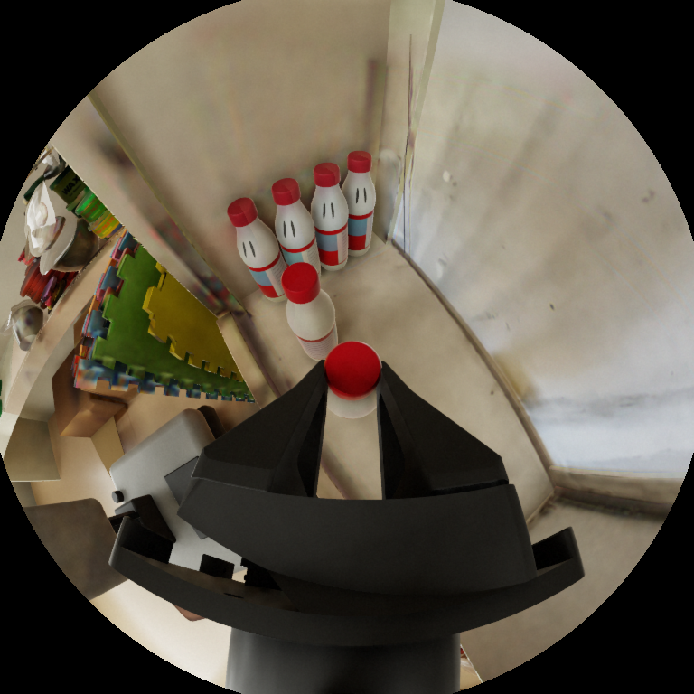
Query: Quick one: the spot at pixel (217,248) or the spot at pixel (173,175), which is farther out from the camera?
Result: spot at pixel (217,248)
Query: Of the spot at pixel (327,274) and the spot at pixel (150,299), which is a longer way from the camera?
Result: spot at pixel (327,274)
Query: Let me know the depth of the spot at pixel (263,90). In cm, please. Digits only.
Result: 10.5
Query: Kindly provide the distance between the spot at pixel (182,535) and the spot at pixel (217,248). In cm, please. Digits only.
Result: 73.5
